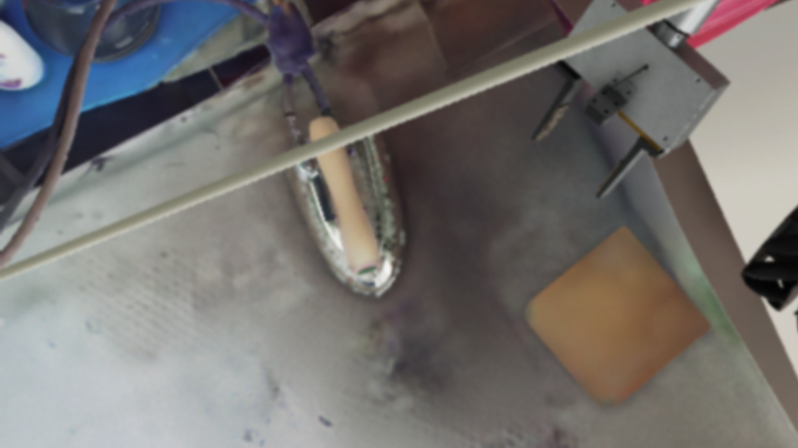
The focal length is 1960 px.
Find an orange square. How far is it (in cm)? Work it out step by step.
Position in the image: (585, 327)
Edges: (562, 363), (667, 275)
Apparent size = sqrt((667 - 562)^2 + (363 - 275)^2) = 137 px
Real size: about 15.6 cm
Depth = focal length * real size / apparent size = 1960 * 15.6 / 137 = 223.2 cm
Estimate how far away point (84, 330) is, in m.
2.190
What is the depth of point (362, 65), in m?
2.264
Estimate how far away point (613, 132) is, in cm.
225.4
